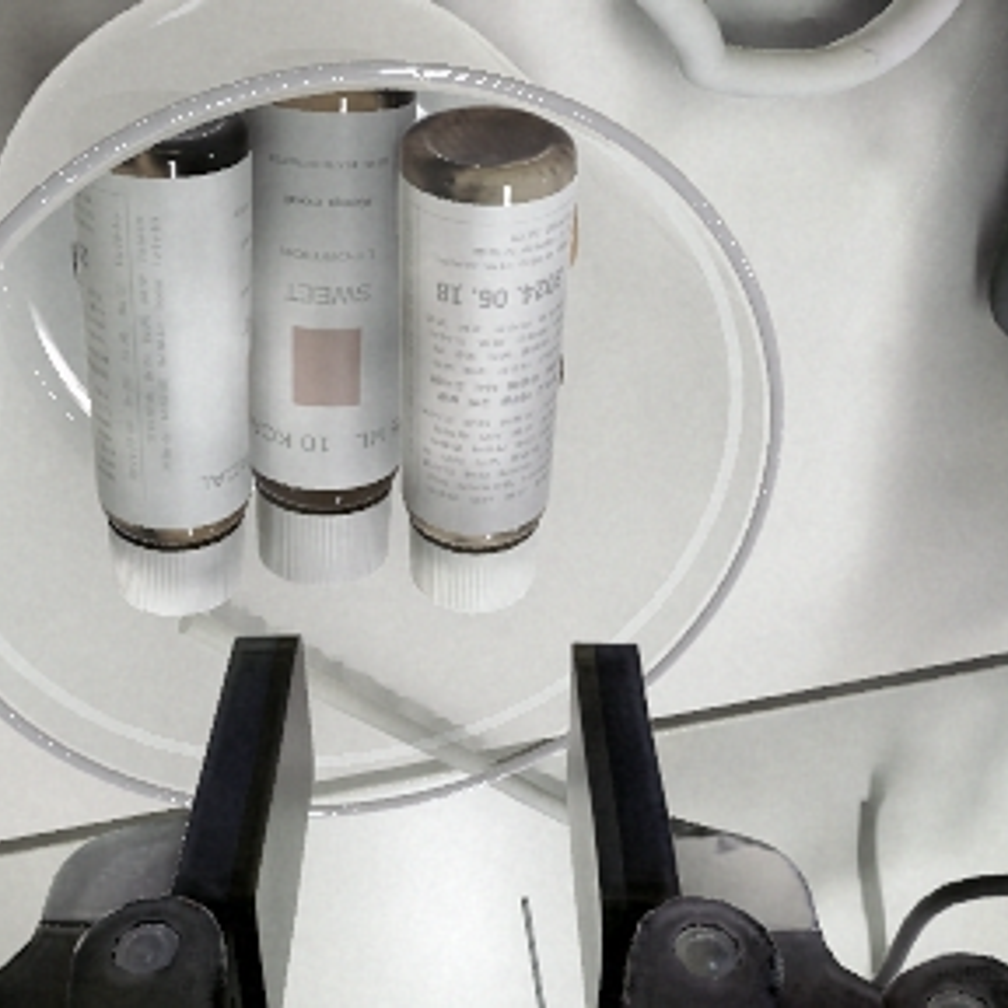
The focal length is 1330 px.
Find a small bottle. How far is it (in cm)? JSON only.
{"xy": [505, 278], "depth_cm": 17.6}
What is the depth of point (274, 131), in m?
0.17
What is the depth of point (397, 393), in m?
0.20
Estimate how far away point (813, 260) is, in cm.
25.4
